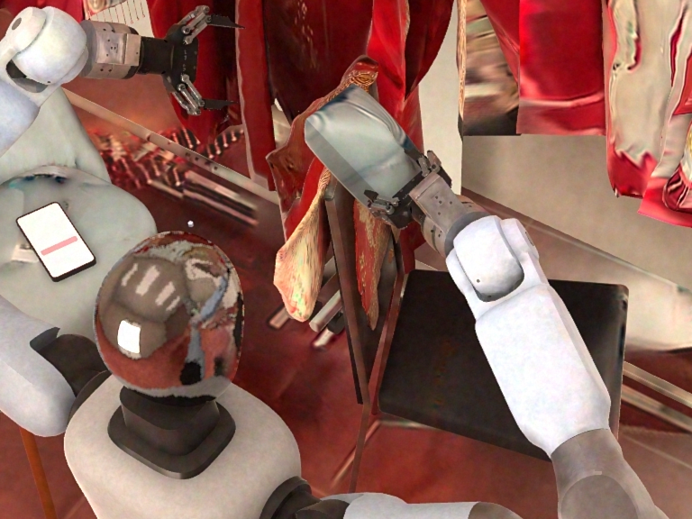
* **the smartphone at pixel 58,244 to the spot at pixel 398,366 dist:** 0.7 meters.
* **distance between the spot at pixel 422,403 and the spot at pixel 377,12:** 0.6 meters.
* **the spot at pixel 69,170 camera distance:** 2.7 meters.
